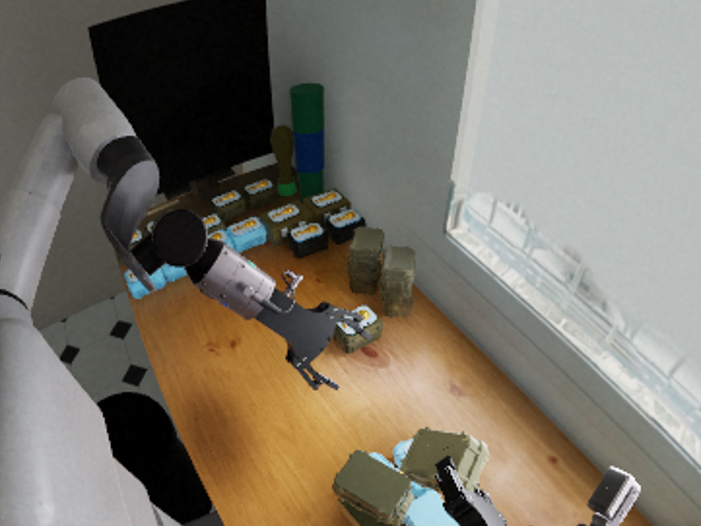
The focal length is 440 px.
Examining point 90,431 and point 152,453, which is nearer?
point 90,431

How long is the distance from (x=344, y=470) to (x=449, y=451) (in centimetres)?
16.9

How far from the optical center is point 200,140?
1181mm

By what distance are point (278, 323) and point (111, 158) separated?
28.4 centimetres

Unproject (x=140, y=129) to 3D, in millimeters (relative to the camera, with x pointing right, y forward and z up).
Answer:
(-562, 1052, 359)

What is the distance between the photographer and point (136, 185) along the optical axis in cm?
45.9

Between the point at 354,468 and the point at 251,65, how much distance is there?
1.054 metres

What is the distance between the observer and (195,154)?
119.5cm

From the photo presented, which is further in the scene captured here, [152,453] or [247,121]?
[247,121]

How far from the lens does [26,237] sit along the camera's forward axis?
0.454m

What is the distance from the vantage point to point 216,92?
1122 millimetres

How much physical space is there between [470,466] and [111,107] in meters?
0.627

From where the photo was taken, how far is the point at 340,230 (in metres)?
1.140

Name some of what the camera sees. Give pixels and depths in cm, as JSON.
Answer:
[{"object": "blue case", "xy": [245, 237], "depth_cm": 113.4}]

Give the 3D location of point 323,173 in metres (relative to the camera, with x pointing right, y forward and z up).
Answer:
(-0.081, 1.267, 0.260)

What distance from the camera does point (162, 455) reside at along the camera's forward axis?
1.050 meters

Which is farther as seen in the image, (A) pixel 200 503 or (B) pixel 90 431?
(A) pixel 200 503

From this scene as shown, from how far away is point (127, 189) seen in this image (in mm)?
446
